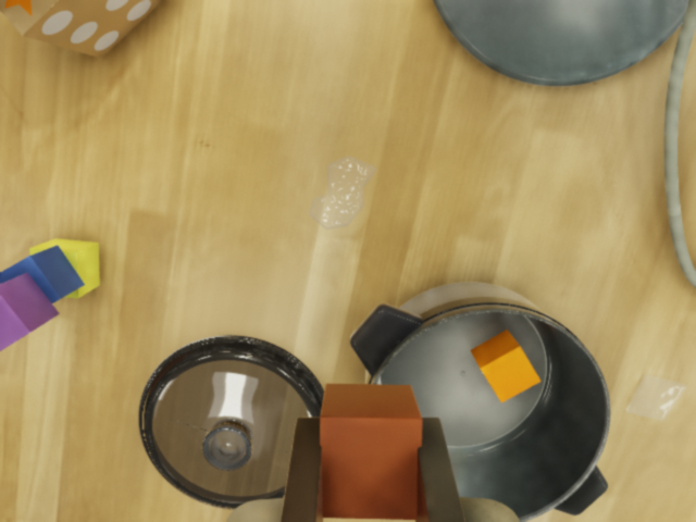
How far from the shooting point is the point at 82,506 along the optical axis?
34.8cm

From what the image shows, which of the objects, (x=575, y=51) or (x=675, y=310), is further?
(x=675, y=310)

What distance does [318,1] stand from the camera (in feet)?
0.893

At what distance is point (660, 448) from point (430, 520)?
0.993 feet

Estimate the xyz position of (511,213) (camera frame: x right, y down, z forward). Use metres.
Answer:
(0.094, -0.027, 0.299)

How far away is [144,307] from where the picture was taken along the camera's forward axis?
0.314 meters

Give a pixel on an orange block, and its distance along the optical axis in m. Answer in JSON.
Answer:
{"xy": [511, 377], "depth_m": 0.292}

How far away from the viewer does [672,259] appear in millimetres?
304

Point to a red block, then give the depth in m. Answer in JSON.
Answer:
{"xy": [356, 485], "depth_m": 0.126}

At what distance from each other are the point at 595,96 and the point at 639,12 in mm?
43

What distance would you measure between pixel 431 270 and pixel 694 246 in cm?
15.2

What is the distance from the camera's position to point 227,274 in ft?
1.012

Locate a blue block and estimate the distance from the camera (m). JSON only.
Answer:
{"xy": [56, 275], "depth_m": 0.264}

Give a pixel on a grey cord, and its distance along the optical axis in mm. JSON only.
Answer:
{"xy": [672, 104], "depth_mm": 259}

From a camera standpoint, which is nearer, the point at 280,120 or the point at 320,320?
the point at 280,120

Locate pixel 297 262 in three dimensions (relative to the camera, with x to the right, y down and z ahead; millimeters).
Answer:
(-30, 1, 306)

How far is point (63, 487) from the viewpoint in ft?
1.131

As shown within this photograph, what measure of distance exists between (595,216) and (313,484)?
249 mm

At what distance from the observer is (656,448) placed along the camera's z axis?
0.335m

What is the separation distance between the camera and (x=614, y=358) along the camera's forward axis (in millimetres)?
320

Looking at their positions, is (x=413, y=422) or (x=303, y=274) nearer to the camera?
(x=413, y=422)
